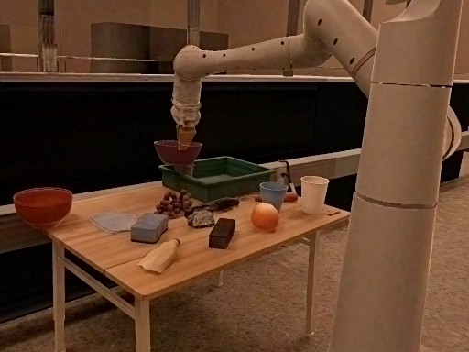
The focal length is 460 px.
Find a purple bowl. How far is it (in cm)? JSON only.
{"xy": [184, 158], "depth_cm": 143.8}
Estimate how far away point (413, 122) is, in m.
0.79
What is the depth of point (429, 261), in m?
0.87
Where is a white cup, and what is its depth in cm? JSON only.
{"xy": [312, 191], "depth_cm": 137.8}
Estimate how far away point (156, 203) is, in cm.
142.3
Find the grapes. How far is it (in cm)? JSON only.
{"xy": [182, 205], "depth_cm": 137.0}
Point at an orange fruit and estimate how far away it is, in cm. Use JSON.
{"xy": [262, 219], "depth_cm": 123.1}
